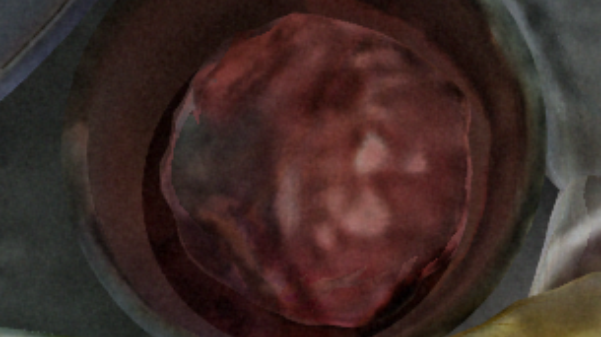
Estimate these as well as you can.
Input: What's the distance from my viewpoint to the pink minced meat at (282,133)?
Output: approx. 0.301 meters
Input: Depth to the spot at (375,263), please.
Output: approx. 0.297 meters
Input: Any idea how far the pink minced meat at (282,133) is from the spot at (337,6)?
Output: approx. 0.054 meters
